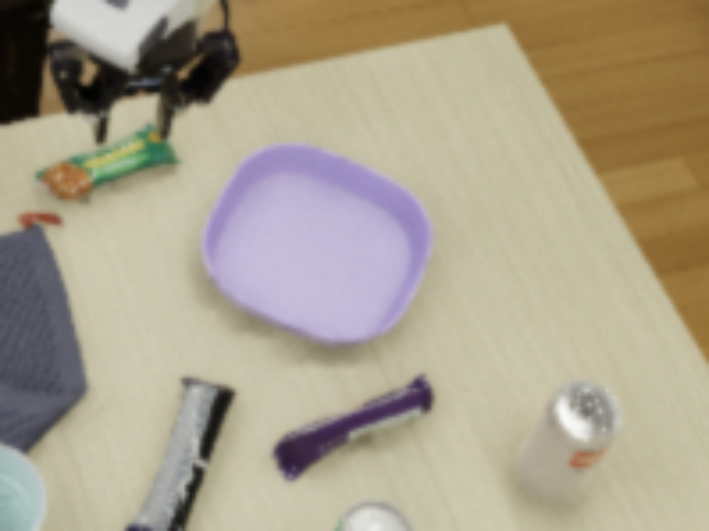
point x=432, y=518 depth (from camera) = 1.52 metres
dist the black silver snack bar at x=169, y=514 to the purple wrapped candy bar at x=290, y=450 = 0.11 metres
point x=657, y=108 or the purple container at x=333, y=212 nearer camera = the purple container at x=333, y=212
